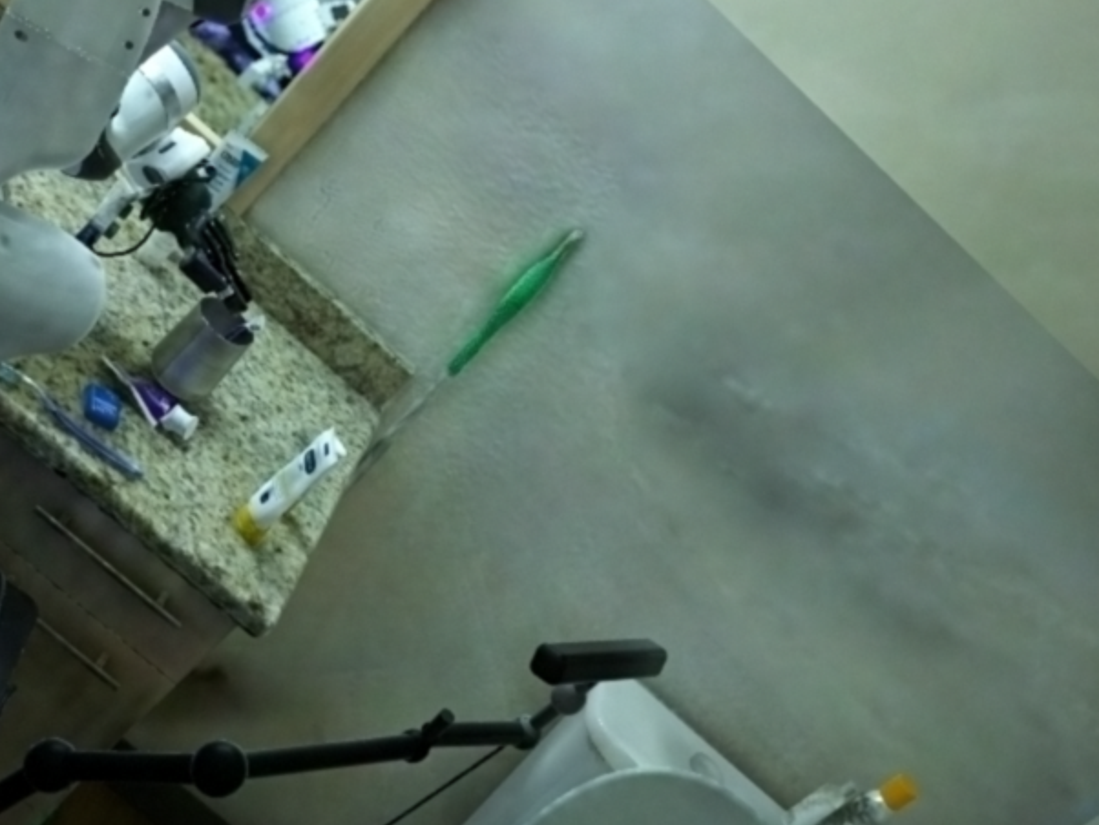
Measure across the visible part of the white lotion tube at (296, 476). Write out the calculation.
Actual span ≈ 13.5 cm
Opposite edges: (252, 519), (334, 440)
Apparent span = sqrt((334 - 252)^2 + (519 - 440)^2) = 114 px
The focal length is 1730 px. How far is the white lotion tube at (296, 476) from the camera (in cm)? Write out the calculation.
Depth = focal length * actual span / apparent span = 1730 * 13.5 / 114 = 204.9 cm
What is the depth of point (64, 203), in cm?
218.3
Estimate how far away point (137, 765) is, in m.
1.32
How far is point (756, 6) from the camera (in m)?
2.06
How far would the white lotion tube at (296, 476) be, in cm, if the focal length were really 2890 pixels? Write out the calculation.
Depth = focal length * actual span / apparent span = 2890 * 13.5 / 114 = 342.2 cm
